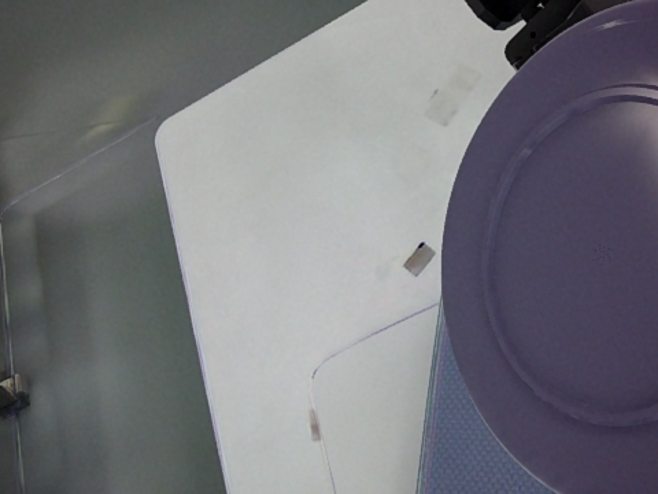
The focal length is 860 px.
ok so the spot at pixel (442, 21) and the power strip located at (13, 398), which one is further away from the camera in this shot
Answer in a sentence.
Checking the spot at pixel (442, 21) against the power strip located at (13, 398), the farther from the camera turns out to be the power strip located at (13, 398).
ok so the spot at pixel (376, 449) and the spot at pixel (129, 380), which one is further away from the camera in this shot
Answer in a sentence.
Checking the spot at pixel (376, 449) against the spot at pixel (129, 380), the farther from the camera turns out to be the spot at pixel (129, 380).
ok so the spot at pixel (655, 162) and the spot at pixel (63, 480), which one is further away from the camera in this shot
Answer in a sentence.
Checking the spot at pixel (655, 162) against the spot at pixel (63, 480), the farther from the camera turns out to be the spot at pixel (63, 480).
Along the viewing direction, how far away is the spot at pixel (577, 480)? Answer in a sentence.
From the viewpoint of this photo, the spot at pixel (577, 480) is 286 mm away.
